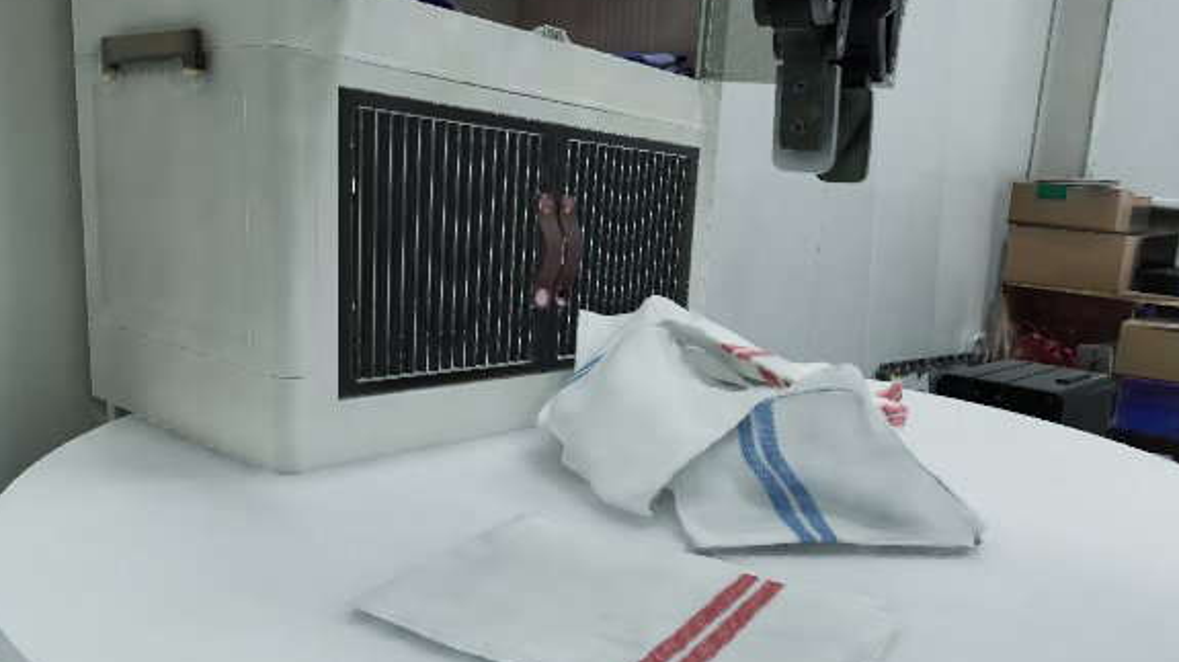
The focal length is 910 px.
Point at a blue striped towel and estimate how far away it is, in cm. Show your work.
Pixel: (794, 451)
Edges: (830, 366), (830, 542)
Size in the image = 542 - 366 = 176 px
Actual size: about 10.6 cm
Distance = focal length * actual size / size in the image = 910 * 10.6 / 176 = 54.8 cm
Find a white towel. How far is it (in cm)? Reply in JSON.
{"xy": [599, 632], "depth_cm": 41.0}
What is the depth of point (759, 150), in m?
1.51
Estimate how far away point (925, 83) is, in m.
2.00
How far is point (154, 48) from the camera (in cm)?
60.9
